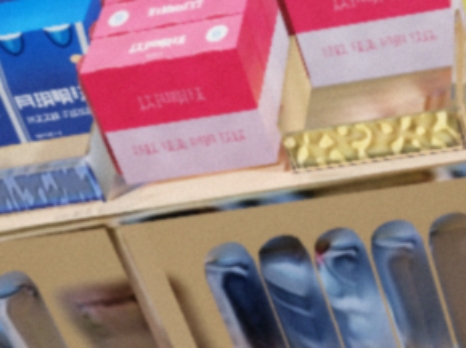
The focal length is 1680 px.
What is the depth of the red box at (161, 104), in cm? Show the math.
Actual span ≈ 20.4 cm
Edge pixels: (93, 117), (268, 86)
Span in pixels = sqrt((268 - 93)^2 + (117 - 86)^2) = 178 px
Distance = focal length * actual span / span in pixels = 1680 * 20.4 / 178 = 192.5 cm
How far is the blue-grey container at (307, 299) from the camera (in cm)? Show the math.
Actual span ≈ 6.3 cm
Edge pixels: (279, 322), (327, 304)
Span in pixels = sqrt((327 - 279)^2 + (322 - 304)^2) = 51 px
Distance = focal length * actual span / span in pixels = 1680 * 6.3 / 51 = 207.5 cm
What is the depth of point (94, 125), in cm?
197.8
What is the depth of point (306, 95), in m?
2.000
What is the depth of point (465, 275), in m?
1.966
